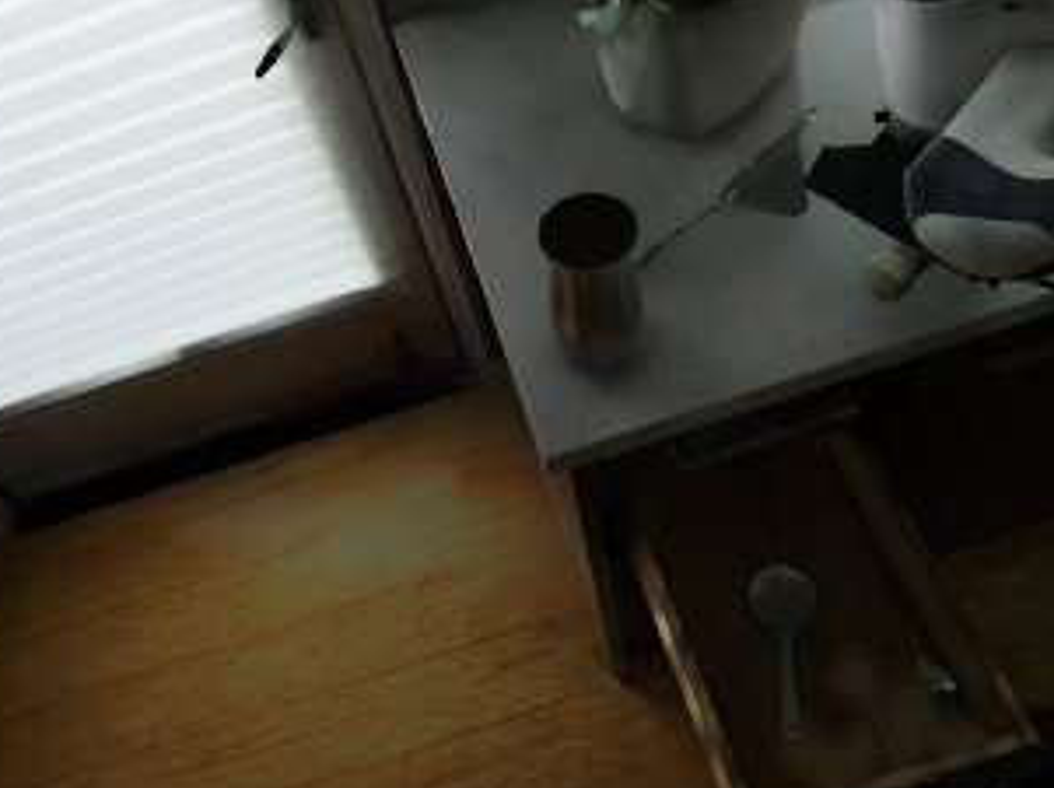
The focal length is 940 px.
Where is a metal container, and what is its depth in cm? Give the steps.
Position in the image: (600, 323)
Edge pixels: (550, 288), (639, 279)
Size in pixels = √((639 - 550)² + (288 - 279)²) = 89 px
Physical size ≈ 7.2 cm
Depth = focal length · physical size / size in pixels = 940 · 7.2 / 89 = 76.0 cm
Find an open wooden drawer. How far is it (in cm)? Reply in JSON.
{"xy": [866, 681], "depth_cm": 94.1}
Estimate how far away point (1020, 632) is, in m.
1.48
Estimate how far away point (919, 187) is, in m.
0.54
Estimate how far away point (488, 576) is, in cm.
170.1
